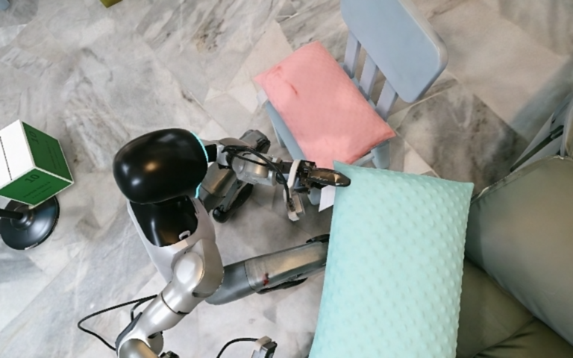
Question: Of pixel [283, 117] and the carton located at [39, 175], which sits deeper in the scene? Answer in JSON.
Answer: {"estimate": "carton located at [39, 175]"}

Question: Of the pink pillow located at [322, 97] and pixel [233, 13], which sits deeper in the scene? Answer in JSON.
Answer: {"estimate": "pixel [233, 13]"}

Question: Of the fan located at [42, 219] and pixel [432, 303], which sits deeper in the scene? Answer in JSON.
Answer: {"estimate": "fan located at [42, 219]"}

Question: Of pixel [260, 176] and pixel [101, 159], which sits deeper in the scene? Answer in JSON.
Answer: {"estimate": "pixel [101, 159]"}

